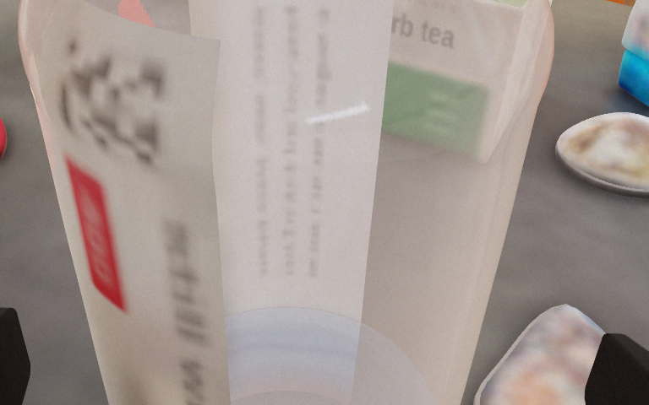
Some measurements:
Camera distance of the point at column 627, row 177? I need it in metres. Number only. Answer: 0.311
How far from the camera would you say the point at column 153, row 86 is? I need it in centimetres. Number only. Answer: 5.8
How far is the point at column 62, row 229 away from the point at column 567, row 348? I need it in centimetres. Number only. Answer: 18.8
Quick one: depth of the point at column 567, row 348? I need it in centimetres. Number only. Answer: 23.6
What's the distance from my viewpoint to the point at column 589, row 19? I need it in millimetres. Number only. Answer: 443
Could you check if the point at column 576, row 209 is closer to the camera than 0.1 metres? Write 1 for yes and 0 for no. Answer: 0
